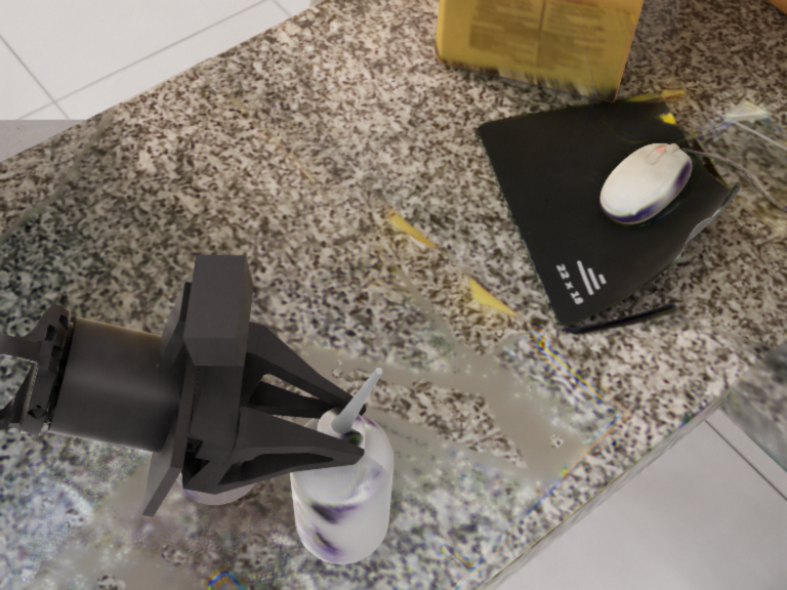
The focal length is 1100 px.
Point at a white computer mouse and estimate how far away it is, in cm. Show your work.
Location: (651, 192)
Opposite edges: (622, 160), (666, 205)
Apparent size = sqrt((666 - 622)**2 + (205 - 160)**2) = 63 px
Real size ~ 5.1 cm
Distance = focal length * real size / apparent size = 1100 * 5.1 / 63 = 89.0 cm
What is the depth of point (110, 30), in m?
1.991
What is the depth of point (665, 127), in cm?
94.2
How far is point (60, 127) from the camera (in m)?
1.530
